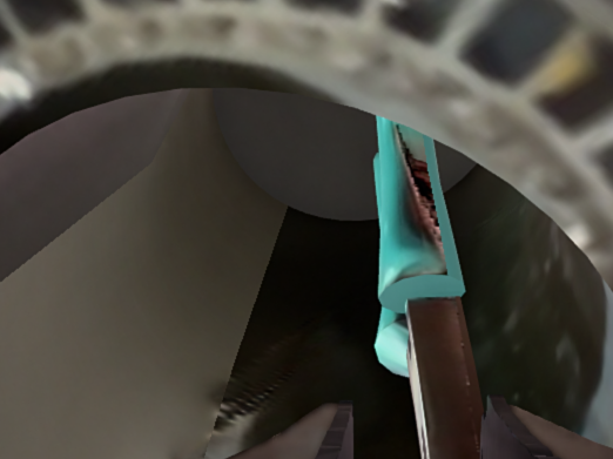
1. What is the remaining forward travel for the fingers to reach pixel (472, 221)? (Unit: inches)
4.4 inches ahead.
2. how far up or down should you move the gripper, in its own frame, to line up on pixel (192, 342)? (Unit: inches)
Go 0.9 inches down.
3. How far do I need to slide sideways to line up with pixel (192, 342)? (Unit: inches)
About 2.2 inches to the left, I think.
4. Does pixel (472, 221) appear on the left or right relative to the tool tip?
Right!
